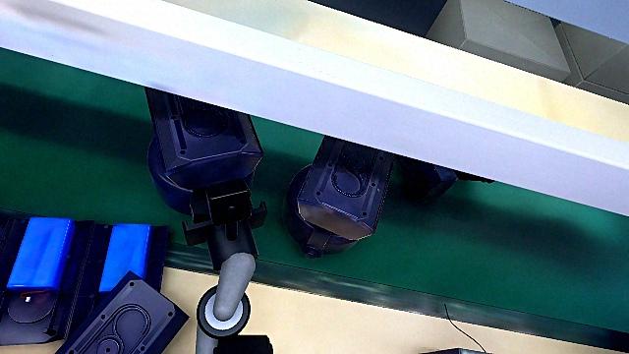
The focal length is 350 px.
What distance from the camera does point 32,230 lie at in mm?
498

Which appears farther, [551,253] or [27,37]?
[551,253]

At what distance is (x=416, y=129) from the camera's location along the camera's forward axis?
26.9 centimetres

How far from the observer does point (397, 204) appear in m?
0.72

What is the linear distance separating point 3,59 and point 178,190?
1.628 ft

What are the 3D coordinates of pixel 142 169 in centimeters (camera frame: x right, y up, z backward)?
(-30.6, 1.3, -62.0)

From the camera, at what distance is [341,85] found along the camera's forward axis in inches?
9.53

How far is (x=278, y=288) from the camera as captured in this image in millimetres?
577

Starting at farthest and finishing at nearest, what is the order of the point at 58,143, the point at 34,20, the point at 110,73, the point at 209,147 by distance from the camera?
the point at 58,143 → the point at 209,147 → the point at 110,73 → the point at 34,20

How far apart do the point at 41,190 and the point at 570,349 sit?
3.182ft

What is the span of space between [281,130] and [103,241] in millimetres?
381

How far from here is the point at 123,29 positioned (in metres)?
0.23

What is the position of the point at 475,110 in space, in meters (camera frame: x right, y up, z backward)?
(0.120, 0.050, -0.262)

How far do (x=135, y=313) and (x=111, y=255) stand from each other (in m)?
0.10

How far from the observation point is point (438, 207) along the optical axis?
2.442 feet

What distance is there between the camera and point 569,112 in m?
1.05

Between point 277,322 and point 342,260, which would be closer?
point 277,322
